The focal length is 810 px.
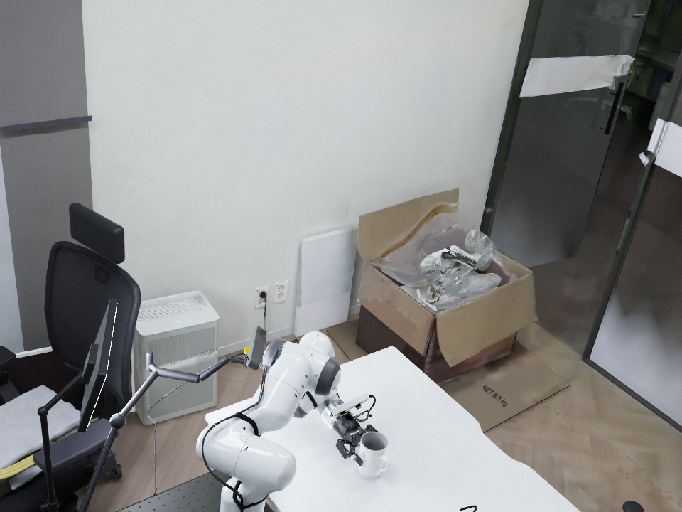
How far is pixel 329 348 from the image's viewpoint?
2.27 m

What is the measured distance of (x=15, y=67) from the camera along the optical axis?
287.3 cm

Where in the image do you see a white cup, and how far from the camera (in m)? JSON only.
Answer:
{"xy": [375, 440], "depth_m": 2.539}

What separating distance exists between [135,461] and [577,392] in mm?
2214

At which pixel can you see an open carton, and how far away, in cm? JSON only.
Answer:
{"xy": [427, 281], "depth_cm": 423.2}

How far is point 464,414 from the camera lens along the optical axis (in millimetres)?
2834

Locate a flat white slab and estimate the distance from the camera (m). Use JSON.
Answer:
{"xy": [319, 252], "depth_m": 4.119}

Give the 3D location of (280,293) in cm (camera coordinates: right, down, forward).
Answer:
(-31.0, 19.1, 415.7)

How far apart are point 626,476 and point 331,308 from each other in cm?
169.3

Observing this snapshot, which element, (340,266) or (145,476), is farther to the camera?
(340,266)

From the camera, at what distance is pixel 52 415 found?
286.9 centimetres

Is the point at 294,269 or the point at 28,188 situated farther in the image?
the point at 294,269

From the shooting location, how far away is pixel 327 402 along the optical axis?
2.60 m

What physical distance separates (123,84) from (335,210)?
133.3 centimetres

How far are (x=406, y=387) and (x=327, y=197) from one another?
137.9cm

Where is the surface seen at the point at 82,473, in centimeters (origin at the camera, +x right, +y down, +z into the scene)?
(-89.0, 74.7, 281.3)

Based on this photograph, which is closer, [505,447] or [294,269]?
[505,447]

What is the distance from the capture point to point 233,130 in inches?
138.94

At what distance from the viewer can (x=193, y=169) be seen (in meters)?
3.51

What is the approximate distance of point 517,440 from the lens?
3.81 meters
